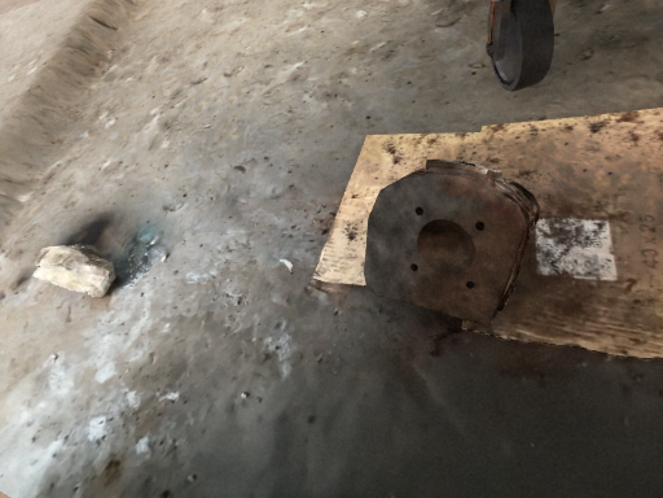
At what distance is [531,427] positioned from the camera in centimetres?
41.1

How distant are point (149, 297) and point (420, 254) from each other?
0.490 m

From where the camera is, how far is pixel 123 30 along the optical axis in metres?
1.341

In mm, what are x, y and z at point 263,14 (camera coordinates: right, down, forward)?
(-199, -685, 1101)

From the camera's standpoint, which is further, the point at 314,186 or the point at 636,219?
the point at 314,186

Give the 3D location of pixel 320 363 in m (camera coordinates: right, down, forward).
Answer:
(-0.015, 0.156, 0.512)

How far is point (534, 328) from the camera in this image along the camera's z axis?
460 millimetres

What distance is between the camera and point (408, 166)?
63.2 cm

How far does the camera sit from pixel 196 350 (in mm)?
579

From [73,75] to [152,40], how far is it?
0.267 metres

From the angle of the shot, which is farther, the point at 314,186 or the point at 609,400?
the point at 314,186

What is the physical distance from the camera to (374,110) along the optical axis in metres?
0.751

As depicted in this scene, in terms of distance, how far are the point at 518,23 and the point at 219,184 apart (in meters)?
0.580

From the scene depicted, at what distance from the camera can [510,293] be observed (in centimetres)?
45.1

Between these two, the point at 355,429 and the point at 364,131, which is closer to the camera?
the point at 355,429

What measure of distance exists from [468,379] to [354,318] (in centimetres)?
16.6

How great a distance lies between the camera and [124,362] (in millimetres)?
606
